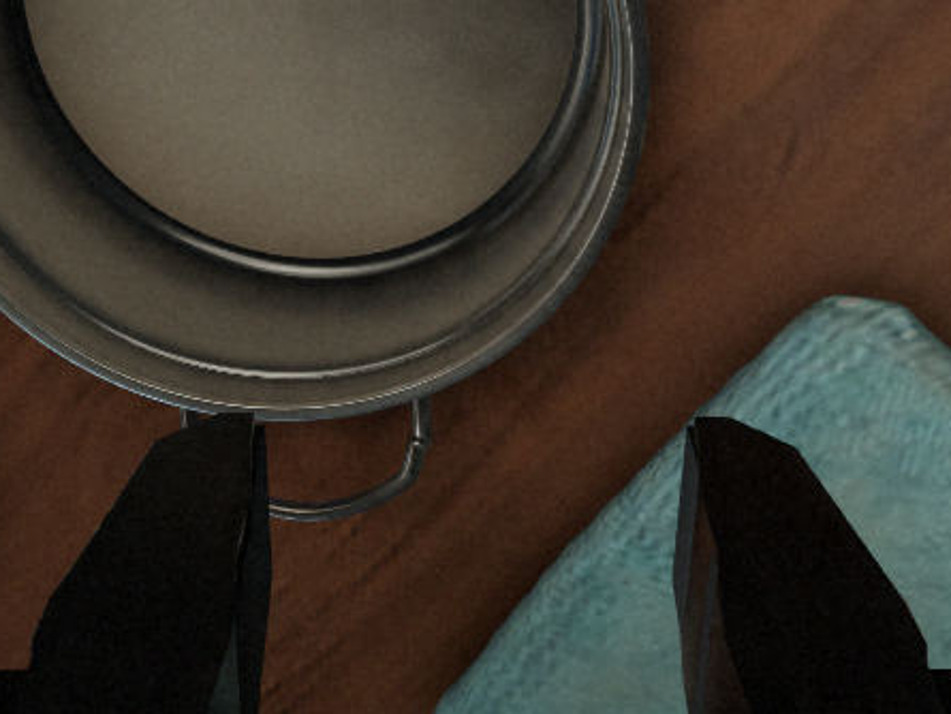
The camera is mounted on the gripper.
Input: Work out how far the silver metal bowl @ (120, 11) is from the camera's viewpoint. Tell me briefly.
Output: Roughly 23.5 cm.
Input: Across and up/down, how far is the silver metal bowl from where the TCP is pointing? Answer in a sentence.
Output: Move the gripper 5.0 cm to the left and 3.3 cm up.
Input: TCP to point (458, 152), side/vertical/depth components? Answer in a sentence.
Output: That's 0.2 cm to the left, 1.3 cm up and 6.9 cm forward.
